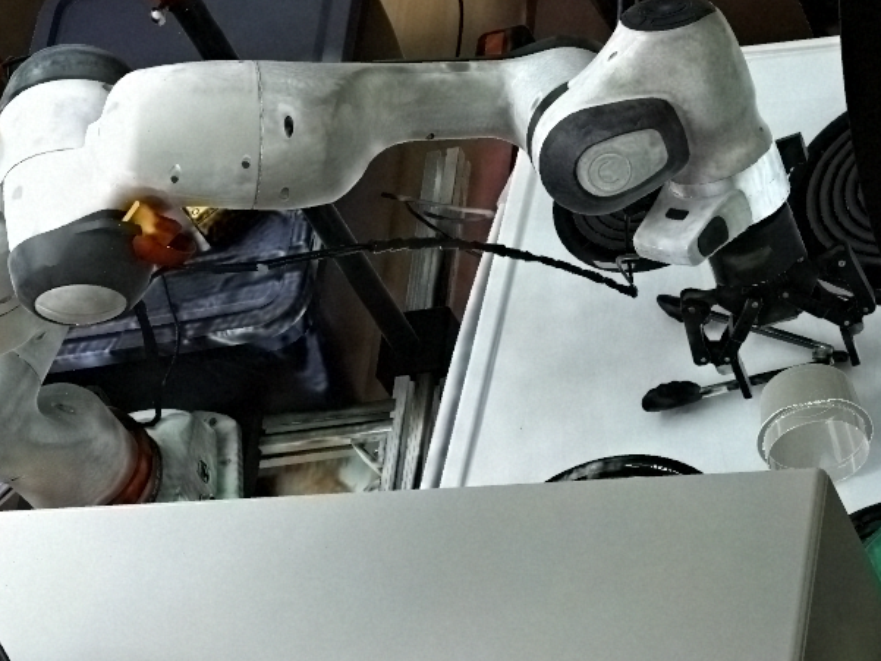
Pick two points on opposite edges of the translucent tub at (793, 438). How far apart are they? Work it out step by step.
Real size ≈ 9.3 cm
Edge pixels: (760, 409), (873, 433)
Size in pixels = √((873 - 760)² + (433 - 409)²) = 116 px
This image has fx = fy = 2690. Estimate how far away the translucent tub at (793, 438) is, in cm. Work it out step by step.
Distance = focal length × real size / size in pixels = 2690 × 9.3 / 116 = 215.7 cm
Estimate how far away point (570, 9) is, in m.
3.890
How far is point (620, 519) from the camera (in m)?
1.301
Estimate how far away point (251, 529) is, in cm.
138.4
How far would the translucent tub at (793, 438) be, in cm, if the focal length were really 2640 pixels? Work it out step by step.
Distance = focal length × real size / size in pixels = 2640 × 9.3 / 116 = 211.7 cm
